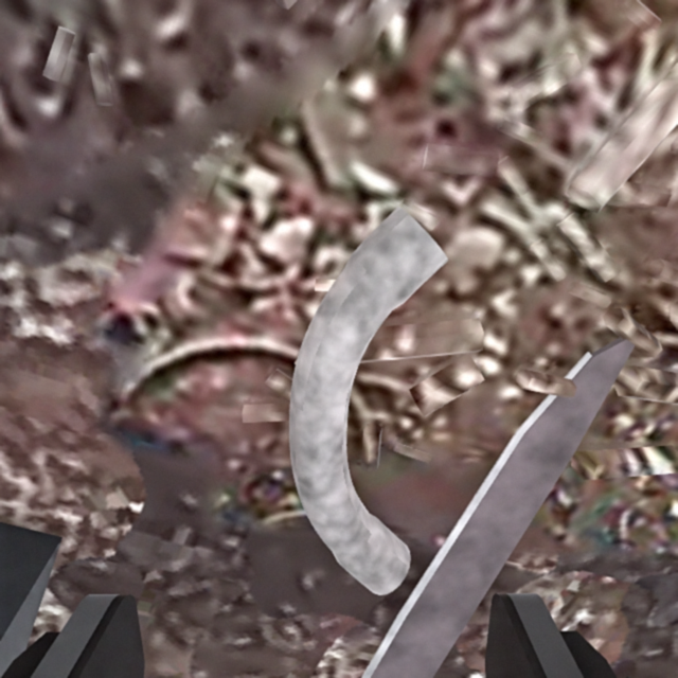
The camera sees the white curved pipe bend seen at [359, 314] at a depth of 140mm.
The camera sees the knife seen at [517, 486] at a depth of 186mm.
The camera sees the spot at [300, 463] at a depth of 159mm.
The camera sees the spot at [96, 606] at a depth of 76mm.
